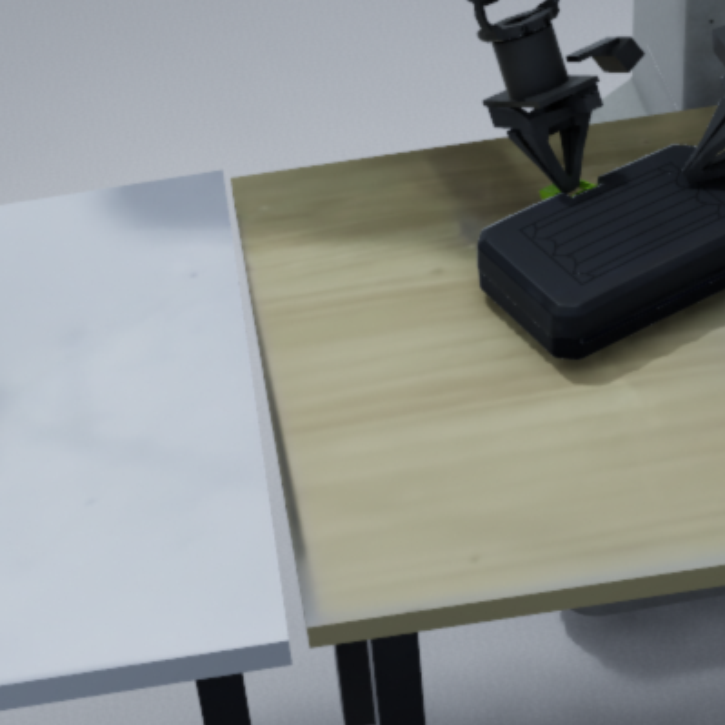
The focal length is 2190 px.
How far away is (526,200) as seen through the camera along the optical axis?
6.904 ft

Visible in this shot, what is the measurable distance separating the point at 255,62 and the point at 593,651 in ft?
4.52

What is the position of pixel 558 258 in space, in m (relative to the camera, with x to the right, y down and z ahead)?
(0.172, -0.091, 1.935)

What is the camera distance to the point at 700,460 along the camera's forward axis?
6.005 feet

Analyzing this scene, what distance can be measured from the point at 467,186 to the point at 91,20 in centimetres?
178.8

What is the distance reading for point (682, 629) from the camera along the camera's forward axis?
267.1cm

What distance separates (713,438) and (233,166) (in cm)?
170.0

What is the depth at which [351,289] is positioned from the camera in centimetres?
202.5

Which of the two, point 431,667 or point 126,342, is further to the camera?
point 431,667

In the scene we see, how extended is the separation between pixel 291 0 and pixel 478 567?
216.9 centimetres

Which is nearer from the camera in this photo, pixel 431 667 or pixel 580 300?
pixel 580 300

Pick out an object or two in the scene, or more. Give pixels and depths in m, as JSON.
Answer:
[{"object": "black tool case", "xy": [558, 282], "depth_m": 1.912}]

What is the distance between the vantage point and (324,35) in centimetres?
368.2

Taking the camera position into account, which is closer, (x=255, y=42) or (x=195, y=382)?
(x=195, y=382)

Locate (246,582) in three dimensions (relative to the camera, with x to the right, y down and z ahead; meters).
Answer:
(-0.094, 0.177, 1.758)

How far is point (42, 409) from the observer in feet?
6.32

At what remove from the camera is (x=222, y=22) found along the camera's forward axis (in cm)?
373.4

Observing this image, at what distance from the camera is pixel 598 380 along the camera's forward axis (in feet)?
6.27
